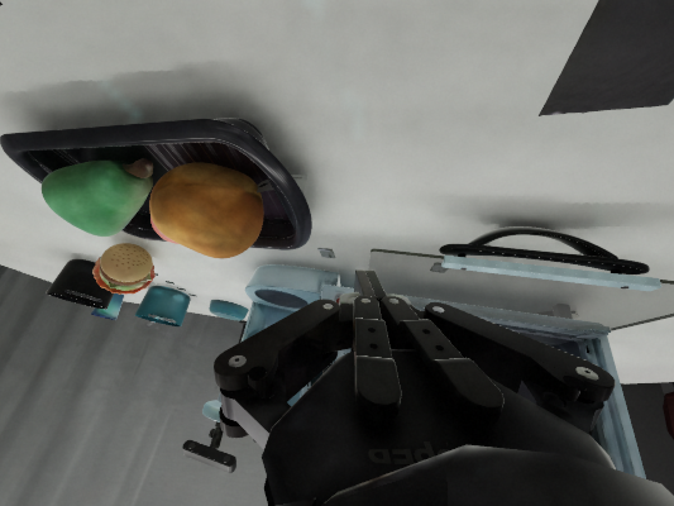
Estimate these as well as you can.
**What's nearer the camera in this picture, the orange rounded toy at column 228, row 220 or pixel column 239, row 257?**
orange rounded toy at column 228, row 220

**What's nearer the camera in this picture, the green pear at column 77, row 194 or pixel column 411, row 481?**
pixel column 411, row 481

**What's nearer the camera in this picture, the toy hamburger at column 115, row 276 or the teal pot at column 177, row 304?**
toy hamburger

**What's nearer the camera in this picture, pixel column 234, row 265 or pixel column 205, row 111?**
pixel column 205, row 111

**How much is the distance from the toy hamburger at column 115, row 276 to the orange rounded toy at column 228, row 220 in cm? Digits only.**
31.6

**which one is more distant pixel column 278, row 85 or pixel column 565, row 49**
pixel column 278, row 85

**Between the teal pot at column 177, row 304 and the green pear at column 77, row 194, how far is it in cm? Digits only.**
52.5

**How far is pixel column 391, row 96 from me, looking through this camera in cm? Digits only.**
15.1

